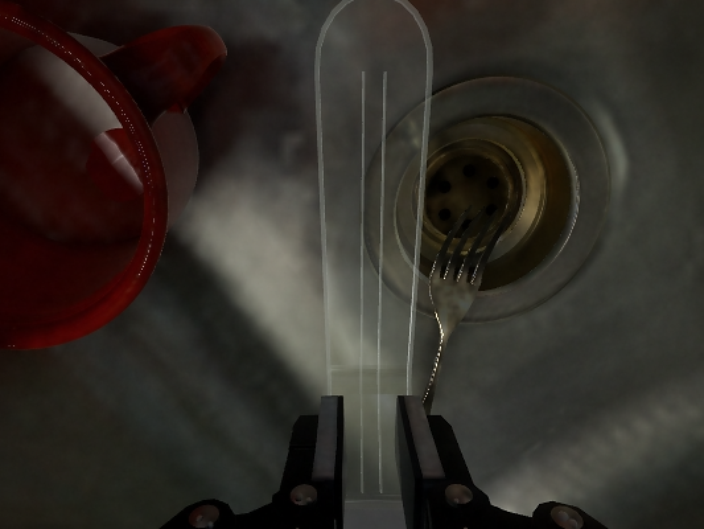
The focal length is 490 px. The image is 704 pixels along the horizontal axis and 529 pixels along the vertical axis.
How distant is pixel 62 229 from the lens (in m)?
0.197

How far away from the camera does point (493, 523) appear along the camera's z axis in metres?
0.090

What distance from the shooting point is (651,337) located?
0.832 feet

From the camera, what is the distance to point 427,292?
0.775 ft

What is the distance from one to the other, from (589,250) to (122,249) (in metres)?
0.211

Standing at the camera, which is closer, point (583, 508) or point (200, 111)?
point (200, 111)

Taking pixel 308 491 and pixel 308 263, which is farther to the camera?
pixel 308 263

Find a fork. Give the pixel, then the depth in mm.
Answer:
(445,307), 233 mm

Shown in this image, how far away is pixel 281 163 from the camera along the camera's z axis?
0.675 ft

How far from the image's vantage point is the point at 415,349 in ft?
0.801

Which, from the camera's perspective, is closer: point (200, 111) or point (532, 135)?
point (200, 111)

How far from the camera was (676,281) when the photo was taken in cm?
24.2

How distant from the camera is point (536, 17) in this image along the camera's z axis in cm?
19.6

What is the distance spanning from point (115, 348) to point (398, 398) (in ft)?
0.438

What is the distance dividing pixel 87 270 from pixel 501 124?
191mm

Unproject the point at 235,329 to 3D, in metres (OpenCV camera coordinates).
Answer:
(-0.054, 0.031, 0.228)

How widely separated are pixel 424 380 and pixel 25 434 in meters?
0.170

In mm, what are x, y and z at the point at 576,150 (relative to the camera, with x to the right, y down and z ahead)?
(100, -51, 219)
